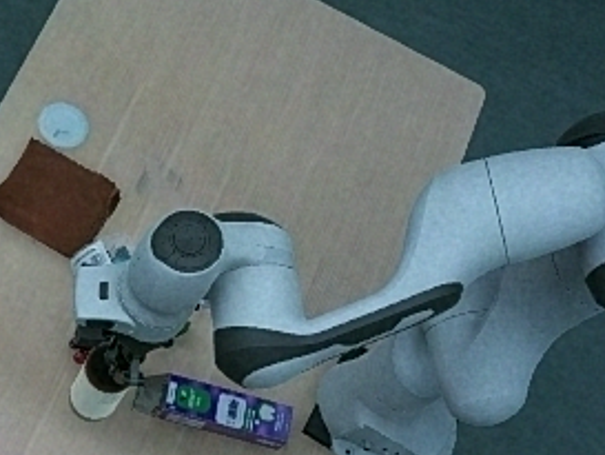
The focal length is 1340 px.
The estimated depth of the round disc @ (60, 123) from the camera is 2.03 m.
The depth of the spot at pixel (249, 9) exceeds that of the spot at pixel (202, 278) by 0.92 m.
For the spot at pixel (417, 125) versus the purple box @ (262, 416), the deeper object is the spot at pixel (417, 125).
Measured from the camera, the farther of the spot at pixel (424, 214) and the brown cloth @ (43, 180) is the brown cloth @ (43, 180).
